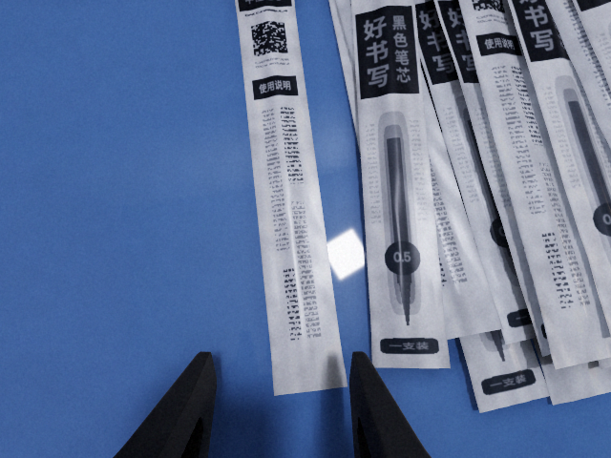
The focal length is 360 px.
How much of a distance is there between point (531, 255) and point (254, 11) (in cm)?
14.2

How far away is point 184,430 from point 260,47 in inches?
5.47

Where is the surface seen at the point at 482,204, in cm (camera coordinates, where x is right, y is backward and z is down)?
(6.5, -13.4, -0.9)

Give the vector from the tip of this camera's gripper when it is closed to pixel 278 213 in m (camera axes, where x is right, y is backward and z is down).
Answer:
(-0.004, -0.037, -0.043)

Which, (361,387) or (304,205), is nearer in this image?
(361,387)

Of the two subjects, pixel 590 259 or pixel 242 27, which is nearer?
pixel 590 259

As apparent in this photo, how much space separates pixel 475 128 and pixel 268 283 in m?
0.10

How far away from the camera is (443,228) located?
12.9 centimetres

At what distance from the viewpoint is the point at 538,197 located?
126 millimetres

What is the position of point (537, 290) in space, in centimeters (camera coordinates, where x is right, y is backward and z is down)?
(7.6, -11.9, 2.0)

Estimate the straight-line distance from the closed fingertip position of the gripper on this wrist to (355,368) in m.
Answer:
0.02

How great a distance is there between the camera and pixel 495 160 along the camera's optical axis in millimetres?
132

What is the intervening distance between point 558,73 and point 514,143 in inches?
1.29

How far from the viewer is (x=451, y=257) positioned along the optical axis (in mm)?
127

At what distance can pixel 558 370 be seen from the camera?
0.13 metres

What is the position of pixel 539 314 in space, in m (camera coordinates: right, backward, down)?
(0.078, -0.122, 0.028)

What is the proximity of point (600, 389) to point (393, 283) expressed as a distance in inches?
3.11

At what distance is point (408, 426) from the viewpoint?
69 millimetres

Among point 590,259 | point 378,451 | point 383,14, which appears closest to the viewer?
point 378,451

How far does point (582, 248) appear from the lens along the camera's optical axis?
12.6 centimetres

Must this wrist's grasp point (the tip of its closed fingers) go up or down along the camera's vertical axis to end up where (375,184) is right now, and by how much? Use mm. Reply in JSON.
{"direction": "up", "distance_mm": 54}

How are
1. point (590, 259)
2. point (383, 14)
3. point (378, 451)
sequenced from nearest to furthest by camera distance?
point (378, 451) < point (590, 259) < point (383, 14)

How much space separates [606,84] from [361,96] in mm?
89

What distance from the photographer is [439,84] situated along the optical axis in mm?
143

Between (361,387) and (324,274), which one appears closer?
(361,387)

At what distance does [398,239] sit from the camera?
0.13 m

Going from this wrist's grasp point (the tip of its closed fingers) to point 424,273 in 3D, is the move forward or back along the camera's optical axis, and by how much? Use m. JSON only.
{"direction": "forward", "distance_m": 0.028}
